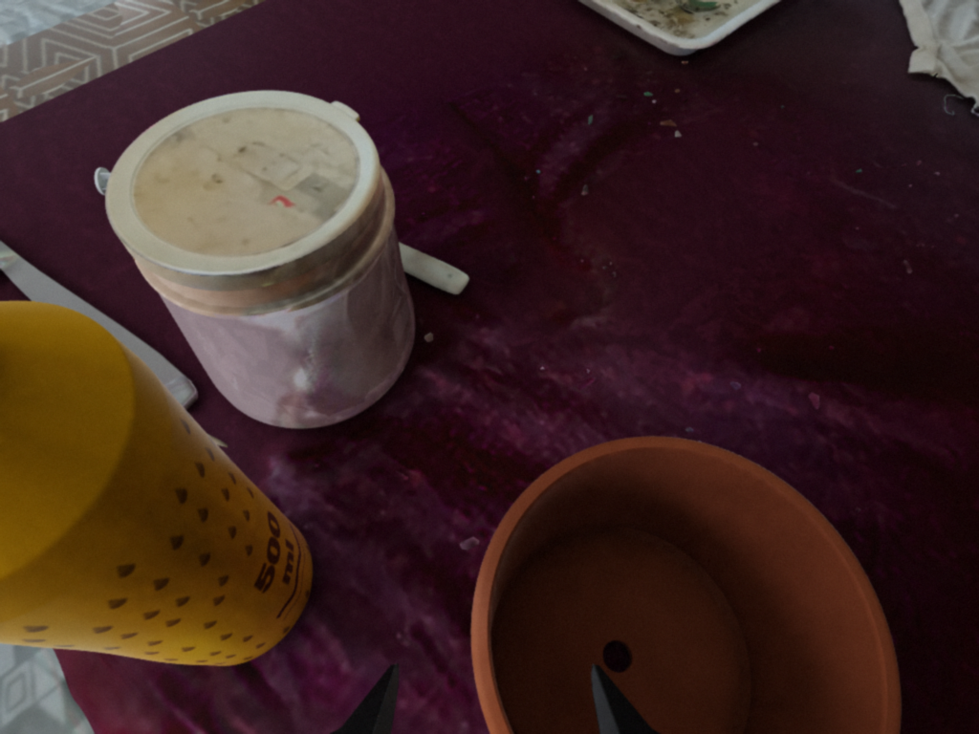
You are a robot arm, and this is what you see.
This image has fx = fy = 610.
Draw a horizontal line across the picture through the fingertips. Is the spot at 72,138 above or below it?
Above.

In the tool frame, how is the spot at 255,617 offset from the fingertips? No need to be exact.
Left: 8 cm, down: 2 cm, forward: 6 cm.

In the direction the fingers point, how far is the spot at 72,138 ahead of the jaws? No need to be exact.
28 cm.

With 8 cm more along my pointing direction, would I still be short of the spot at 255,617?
No.

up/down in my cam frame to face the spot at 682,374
Up.

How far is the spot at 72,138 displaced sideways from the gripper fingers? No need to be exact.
Left: 27 cm.

